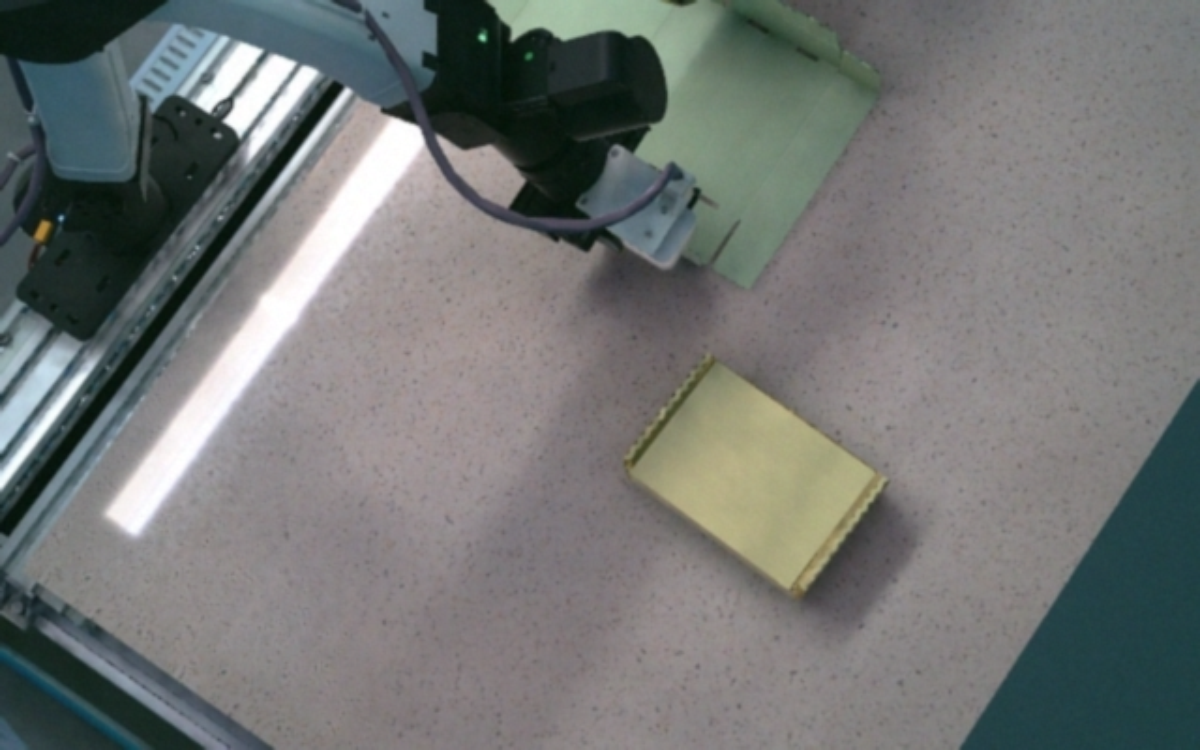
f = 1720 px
### Tell me how long the yellow cardboard box seen at 801,486 is, end to end. I need it in inches. Reply in plain English.
Estimated 6.2 inches.

### The yellow cardboard box seen at 801,486 — how wide is it in reality? I need it in inches. Reply in plain English.
Probably around 4.2 inches.

### What's the camera's distance to the yellow cardboard box seen at 801,486? I need it in inches. Reply in plain English.
Looks like 46.8 inches.

